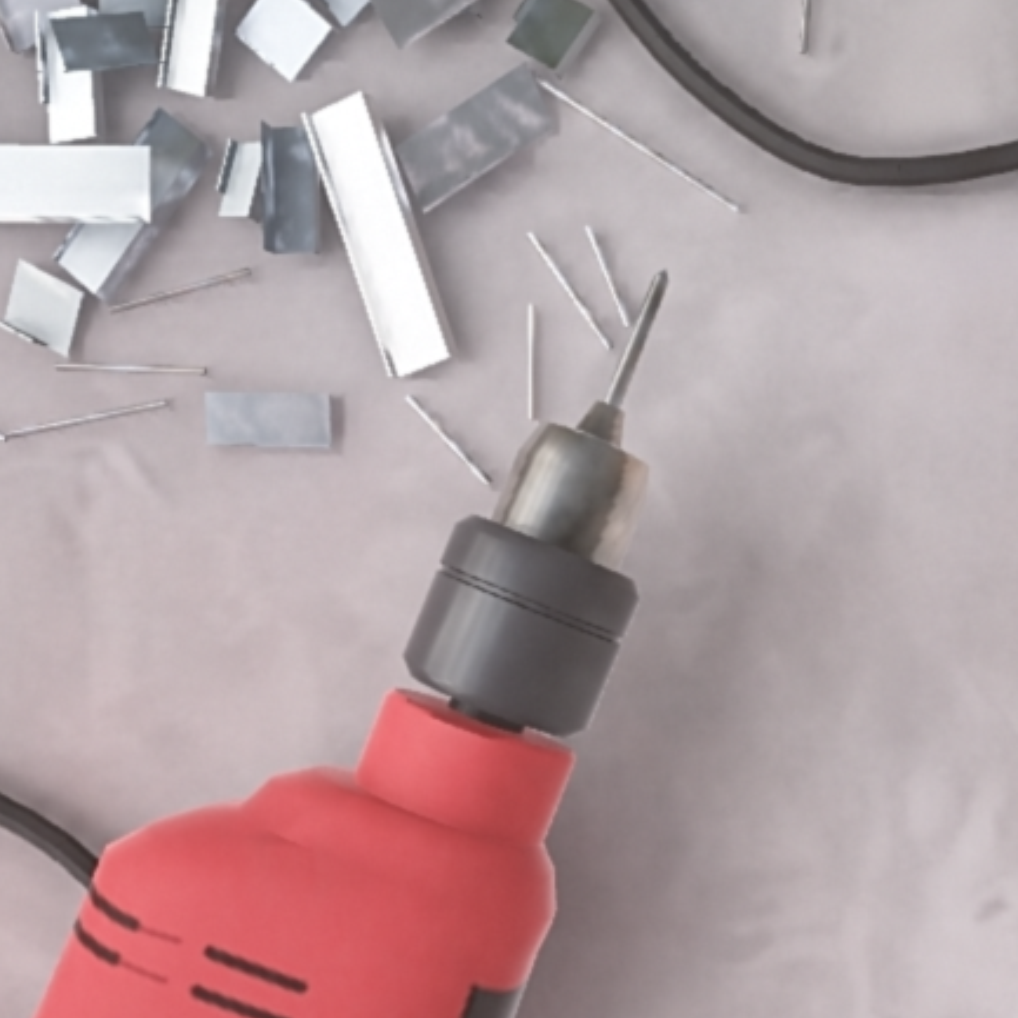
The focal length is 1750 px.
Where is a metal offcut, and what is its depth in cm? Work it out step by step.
Pixel: (384, 271)
Edge pixels: (337, 103), (424, 366)
Size in the image = √((424 - 337)² + (366 - 103)²) = 277 px
True size ≈ 6.0 cm
Depth = focal length × true size / size in the image = 1750 × 6.0 / 277 = 37.9 cm
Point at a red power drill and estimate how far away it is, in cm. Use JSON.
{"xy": [238, 955], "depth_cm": 31.9}
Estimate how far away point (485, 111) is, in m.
0.390
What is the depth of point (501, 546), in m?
0.330
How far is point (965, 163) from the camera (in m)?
0.382
